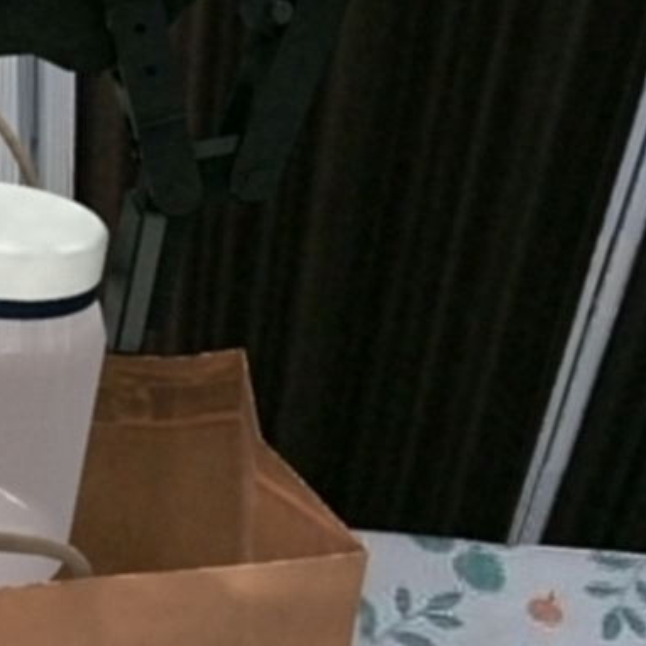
What depth does the camera see pixel (105, 17) at?
190 mm
What distance separates pixel (438, 450) from the camera?
939 mm
Depth-wise, which is further back, pixel (506, 104) or pixel (589, 259)?
pixel (589, 259)
What distance separates pixel (438, 450) from pixel (388, 295)?
205 mm
